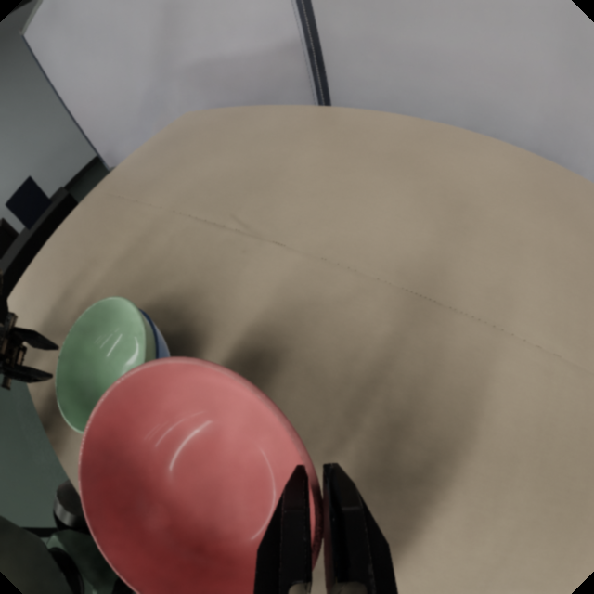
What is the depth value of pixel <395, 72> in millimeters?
481 mm
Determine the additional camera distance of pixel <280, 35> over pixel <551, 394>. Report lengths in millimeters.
336 mm
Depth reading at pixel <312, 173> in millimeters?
385 mm
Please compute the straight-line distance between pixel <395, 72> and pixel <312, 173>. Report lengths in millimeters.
419 mm
